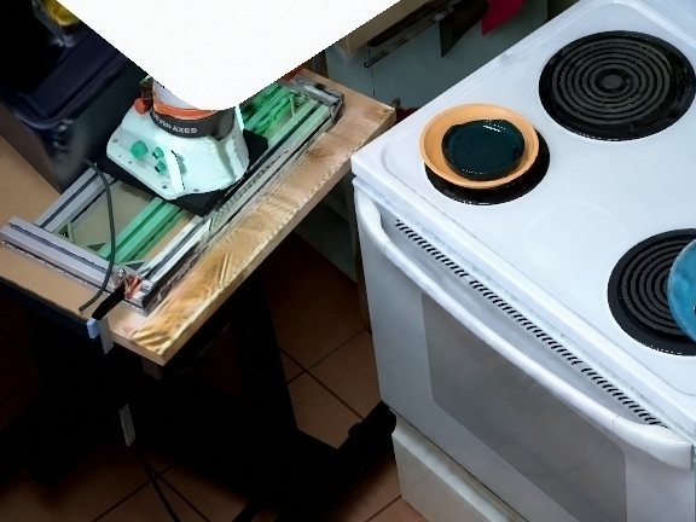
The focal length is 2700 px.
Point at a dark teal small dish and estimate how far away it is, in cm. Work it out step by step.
Pixel: (468, 140)
Edges: (442, 152), (524, 148)
Apparent size = sqrt((524 - 442)**2 + (152 - 148)**2) = 82 px
Real size ~ 12.4 cm
Depth = focal length * real size / apparent size = 2700 * 12.4 / 82 = 408.3 cm
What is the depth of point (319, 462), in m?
4.759
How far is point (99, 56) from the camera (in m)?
4.111
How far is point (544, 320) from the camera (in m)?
3.977
